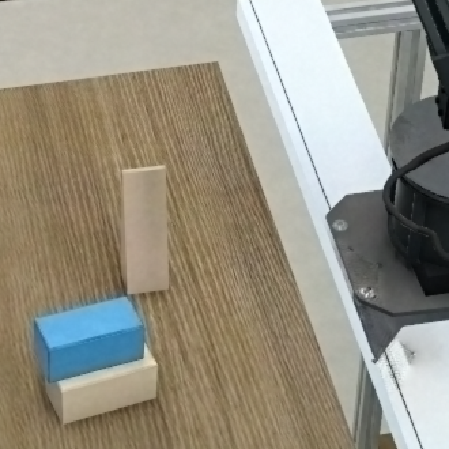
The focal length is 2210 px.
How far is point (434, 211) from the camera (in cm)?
139.6
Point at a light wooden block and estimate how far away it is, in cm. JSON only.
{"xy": [74, 400], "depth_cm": 134.0}
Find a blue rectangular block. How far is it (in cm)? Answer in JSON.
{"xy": [104, 342], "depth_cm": 132.7}
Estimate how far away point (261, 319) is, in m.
1.410
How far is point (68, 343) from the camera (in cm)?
132.1
